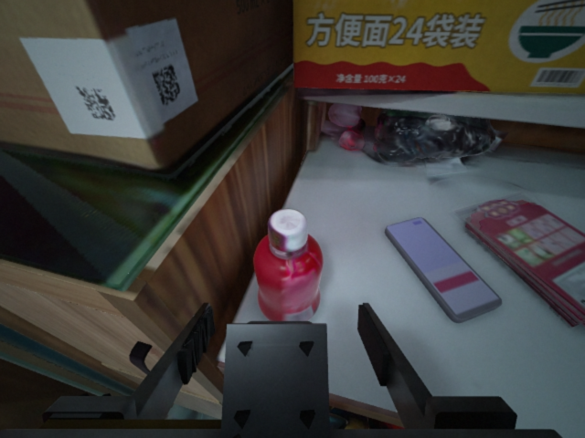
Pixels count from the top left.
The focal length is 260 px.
distance camera the wooden cabinet at column 132, row 345
(Unit: inches) Digits only. 11.8
Farther one, the red card packet at column 537, row 232 or the pink lumps at column 355, row 132? pink lumps
Depth estimate for the phone at column 452, row 273, please. (Unit: inches) Digits only. 13.4
The red drink bottle at column 292, row 270 — depth? (Unit: inches) Digits only. 9.2
The spot at pixel column 473, row 276 farther than the spot at pixel column 157, row 26 by? (Unit: inches) Digits only. 5.3
Need depth of the spot at pixel column 432, row 79 from the camera. (Unit: inches) Digits only. 15.7
At what distance from the camera does the spot at pixel column 478, row 86 appear? (Unit: inches) Digits only. 15.8
Estimate the distance between the camera and the spot at pixel column 331, row 61. (Unit: inches) Digits only. 15.3
